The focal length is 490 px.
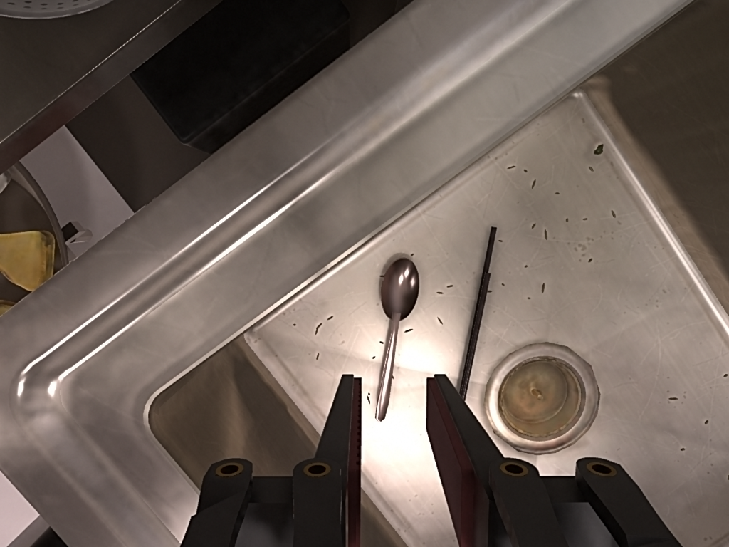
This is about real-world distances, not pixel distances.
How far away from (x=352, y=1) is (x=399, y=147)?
86.4cm

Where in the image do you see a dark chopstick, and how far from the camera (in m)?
(485, 282), 0.446 m

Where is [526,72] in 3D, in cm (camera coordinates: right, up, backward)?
(8.2, 10.1, -24.5)

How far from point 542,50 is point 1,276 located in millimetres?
1024

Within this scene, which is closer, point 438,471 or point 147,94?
point 438,471

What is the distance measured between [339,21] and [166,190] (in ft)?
2.25

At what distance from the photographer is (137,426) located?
26.4 cm

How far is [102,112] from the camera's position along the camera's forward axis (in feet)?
3.23

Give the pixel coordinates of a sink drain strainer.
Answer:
(527, 401)

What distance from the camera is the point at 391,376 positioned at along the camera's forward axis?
1.505 feet

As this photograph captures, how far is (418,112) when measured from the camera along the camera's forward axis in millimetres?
247

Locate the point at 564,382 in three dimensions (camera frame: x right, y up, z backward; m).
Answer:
(0.205, -0.112, -0.498)

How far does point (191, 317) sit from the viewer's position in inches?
10.13

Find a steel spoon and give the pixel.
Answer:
(401, 290)

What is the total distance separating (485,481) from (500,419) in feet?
1.30

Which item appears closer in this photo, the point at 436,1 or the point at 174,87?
the point at 436,1

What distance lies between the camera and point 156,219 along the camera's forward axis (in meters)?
0.24

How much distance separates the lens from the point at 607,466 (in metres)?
0.11

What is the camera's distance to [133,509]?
0.27 m
